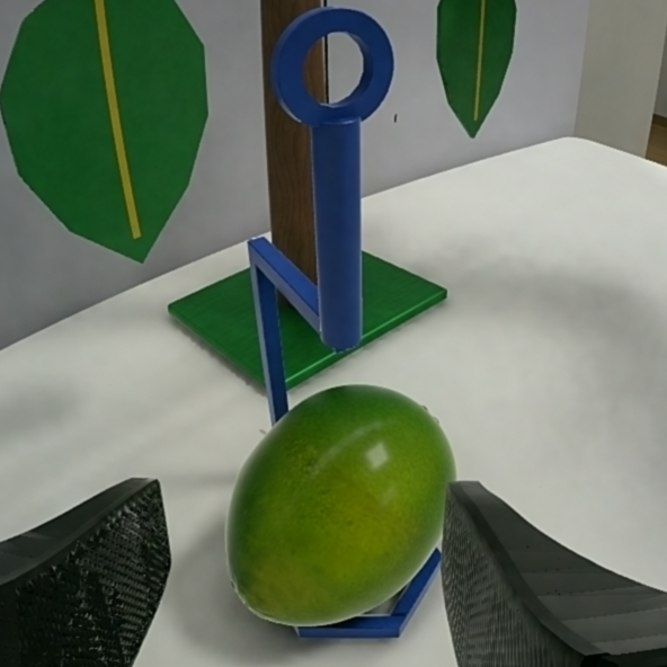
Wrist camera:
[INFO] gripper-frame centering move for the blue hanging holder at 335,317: 0.005 m right and 0.034 m up.
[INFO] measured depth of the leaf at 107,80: 0.170 m.
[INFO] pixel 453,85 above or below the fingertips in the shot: Above.
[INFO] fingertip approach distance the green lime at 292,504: 0.042 m.
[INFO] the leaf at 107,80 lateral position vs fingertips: 0.077 m left.
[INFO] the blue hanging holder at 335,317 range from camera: 0.132 m.
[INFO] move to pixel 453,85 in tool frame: 0.060 m right, 0.129 m up and 0.224 m forward.
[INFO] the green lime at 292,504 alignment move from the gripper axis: 0.007 m left and 0.019 m down.
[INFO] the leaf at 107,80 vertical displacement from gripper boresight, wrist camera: 0.109 m up.
